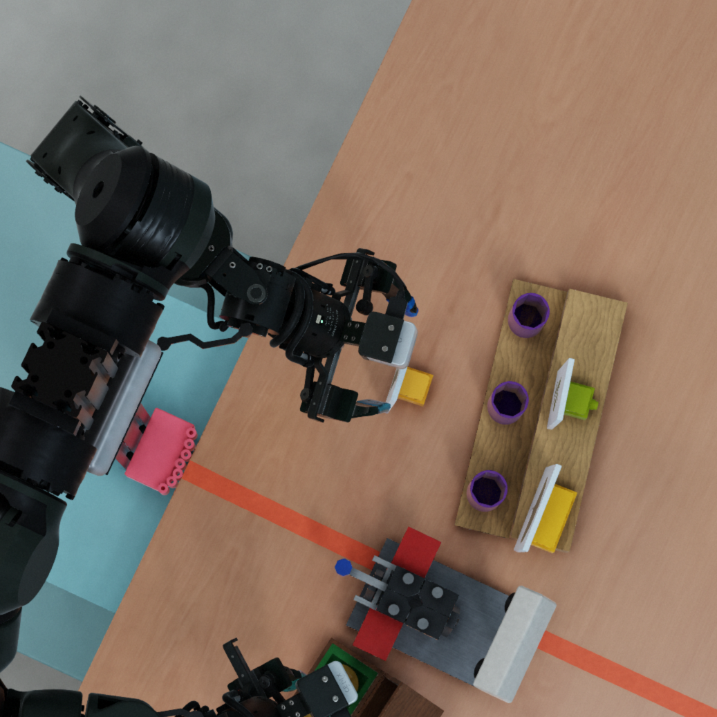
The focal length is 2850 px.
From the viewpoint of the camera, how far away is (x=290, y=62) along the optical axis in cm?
365.9

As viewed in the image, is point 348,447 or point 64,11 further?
point 64,11

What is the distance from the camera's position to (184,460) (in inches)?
113.04

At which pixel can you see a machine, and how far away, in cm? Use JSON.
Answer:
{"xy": [495, 650], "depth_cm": 265.4}

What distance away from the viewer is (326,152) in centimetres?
364.6

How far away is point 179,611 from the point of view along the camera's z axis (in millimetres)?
2840

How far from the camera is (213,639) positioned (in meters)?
2.838

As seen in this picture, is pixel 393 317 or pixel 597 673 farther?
pixel 597 673

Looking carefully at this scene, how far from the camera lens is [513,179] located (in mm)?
2895

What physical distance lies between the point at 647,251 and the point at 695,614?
369 mm

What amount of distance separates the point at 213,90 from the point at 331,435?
0.910m

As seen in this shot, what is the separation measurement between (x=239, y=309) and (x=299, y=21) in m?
1.167

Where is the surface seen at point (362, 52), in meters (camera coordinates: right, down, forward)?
(0.005, -0.394, 3.662)

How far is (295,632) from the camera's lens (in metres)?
2.839

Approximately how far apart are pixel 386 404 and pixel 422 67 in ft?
1.293

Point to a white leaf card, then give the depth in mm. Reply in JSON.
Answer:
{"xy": [402, 384], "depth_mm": 2845}

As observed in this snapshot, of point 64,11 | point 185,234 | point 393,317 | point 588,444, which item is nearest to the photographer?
point 185,234

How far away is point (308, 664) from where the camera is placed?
2.836 metres

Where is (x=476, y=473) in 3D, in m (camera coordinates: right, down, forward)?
(0.118, 0.115, 2.852)
